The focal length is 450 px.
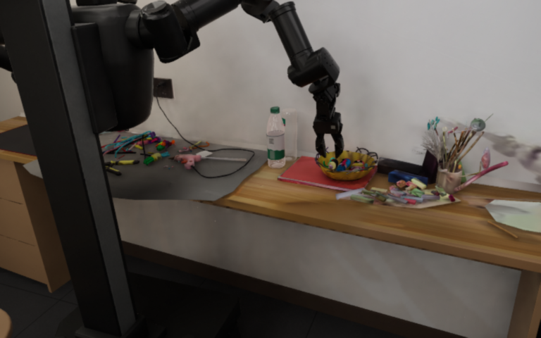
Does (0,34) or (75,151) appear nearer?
(75,151)

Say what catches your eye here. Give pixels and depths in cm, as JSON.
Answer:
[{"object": "white sheet", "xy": [508, 212], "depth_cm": 131.0}, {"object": "clear water bottle", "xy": [273, 150], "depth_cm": 164.5}, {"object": "blue box", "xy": [395, 174], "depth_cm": 149.1}, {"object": "black case", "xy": [414, 168], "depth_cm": 151.9}]

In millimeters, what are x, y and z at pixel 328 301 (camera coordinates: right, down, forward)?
(256, 586, 1990)

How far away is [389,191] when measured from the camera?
147.3 cm

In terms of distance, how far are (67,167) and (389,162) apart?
1.018 metres

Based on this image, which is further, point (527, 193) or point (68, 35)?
point (527, 193)

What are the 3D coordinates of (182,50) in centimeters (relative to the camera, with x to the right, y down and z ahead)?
(-23.7, -31.9, 121.1)

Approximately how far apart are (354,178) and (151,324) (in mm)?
860

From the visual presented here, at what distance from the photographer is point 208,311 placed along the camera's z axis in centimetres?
165.3

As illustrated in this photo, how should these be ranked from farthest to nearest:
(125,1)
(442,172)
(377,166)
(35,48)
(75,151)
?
(377,166) > (442,172) > (125,1) > (75,151) > (35,48)

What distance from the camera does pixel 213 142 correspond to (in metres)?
1.948

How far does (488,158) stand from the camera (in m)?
1.229

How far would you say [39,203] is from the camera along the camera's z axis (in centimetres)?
210.6

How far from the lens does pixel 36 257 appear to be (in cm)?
218.4

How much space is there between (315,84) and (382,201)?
41.4 cm

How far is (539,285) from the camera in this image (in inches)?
44.25

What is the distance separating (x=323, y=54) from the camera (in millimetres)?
1270

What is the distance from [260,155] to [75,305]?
46.98 inches
